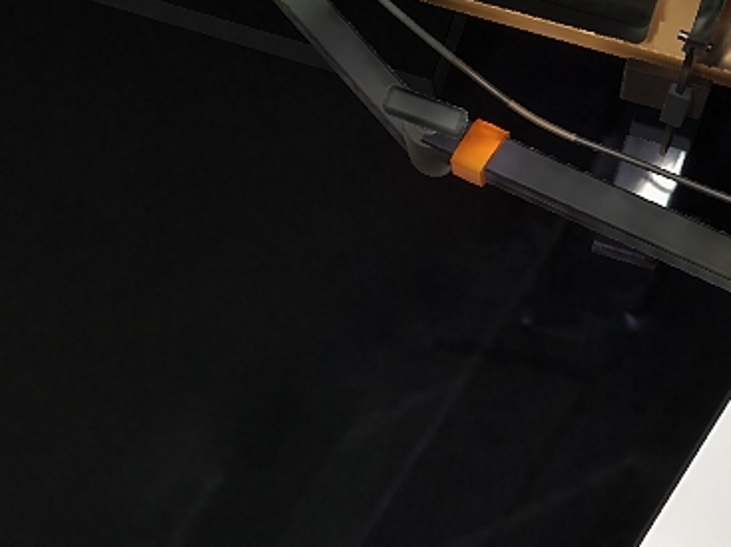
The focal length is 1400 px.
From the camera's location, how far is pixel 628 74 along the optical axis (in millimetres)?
972

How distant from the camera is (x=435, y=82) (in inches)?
59.40

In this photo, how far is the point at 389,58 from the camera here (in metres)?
1.491

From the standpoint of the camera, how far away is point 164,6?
5.111 ft

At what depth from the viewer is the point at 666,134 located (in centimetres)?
105.5

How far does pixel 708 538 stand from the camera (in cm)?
84.3

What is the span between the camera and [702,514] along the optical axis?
0.846 metres
